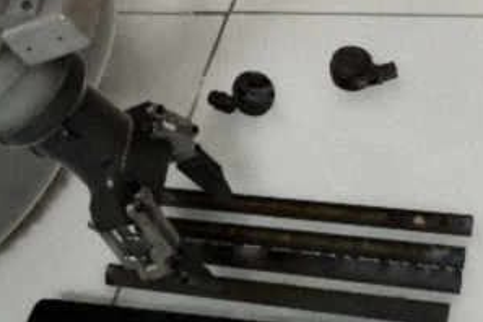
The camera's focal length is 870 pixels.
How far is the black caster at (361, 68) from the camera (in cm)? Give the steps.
True span: about 6.1 cm
Edges: (330, 68), (396, 68)
Apparent span = 396 - 330 = 66 px
Depth = focal length * true span / apparent span = 870 * 6.1 / 66 = 80.4 cm
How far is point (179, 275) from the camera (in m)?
0.567
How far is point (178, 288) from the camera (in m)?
0.696
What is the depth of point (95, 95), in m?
0.504
